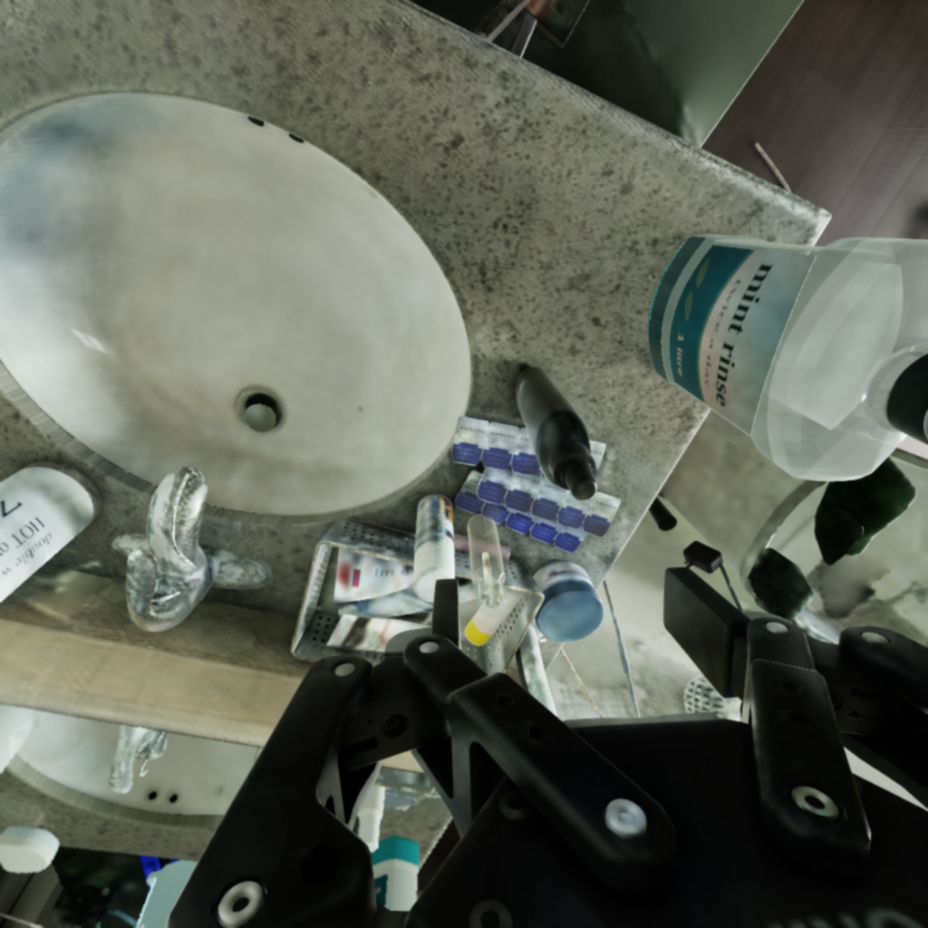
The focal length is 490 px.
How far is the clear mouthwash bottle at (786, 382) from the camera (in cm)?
27.7
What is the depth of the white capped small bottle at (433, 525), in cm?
46.3
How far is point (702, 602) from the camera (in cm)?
13.5
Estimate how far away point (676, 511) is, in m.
1.33
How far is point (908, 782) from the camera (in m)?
0.10
